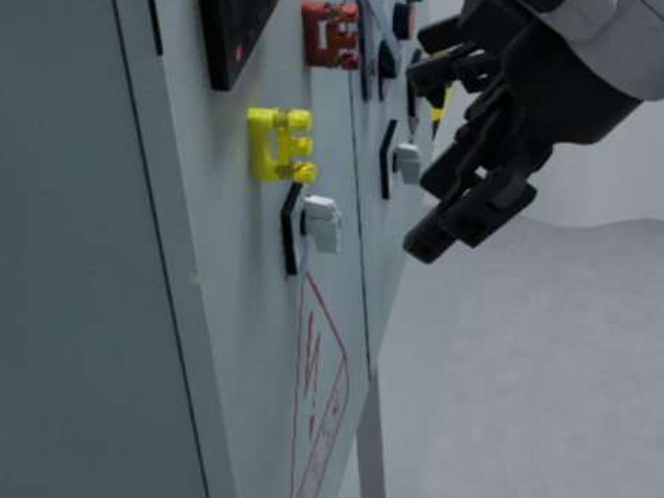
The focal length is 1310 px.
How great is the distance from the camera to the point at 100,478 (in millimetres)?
802

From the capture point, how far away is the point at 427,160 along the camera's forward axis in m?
1.389

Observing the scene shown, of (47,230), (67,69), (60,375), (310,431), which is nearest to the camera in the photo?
(67,69)

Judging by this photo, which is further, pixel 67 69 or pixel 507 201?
pixel 507 201

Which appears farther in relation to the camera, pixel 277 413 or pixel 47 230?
pixel 277 413

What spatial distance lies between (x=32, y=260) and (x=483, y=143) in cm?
25.8

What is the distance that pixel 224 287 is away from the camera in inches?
28.13

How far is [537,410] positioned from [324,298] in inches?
62.33

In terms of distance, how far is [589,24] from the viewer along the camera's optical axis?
66.7 cm

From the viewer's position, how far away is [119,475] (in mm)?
796

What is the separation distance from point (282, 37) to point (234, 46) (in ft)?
0.414

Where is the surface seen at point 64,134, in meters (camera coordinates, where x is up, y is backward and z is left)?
(0.055, -0.631, 0.129)

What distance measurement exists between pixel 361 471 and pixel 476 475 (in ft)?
1.416

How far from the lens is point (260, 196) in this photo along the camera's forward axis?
0.767 m

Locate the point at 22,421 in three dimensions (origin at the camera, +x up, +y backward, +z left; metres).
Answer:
(-0.103, -0.783, 0.185)

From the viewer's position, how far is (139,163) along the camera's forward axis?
0.632 m

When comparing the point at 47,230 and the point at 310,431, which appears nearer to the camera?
the point at 47,230

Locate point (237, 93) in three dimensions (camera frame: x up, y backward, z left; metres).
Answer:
(0.084, -0.703, 0.051)

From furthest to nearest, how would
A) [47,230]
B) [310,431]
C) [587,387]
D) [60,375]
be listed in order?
[587,387] > [310,431] > [60,375] > [47,230]

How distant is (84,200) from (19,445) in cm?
21.4

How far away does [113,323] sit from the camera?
27.92 inches

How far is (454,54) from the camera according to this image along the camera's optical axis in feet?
3.097

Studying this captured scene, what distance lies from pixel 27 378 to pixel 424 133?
0.683 metres
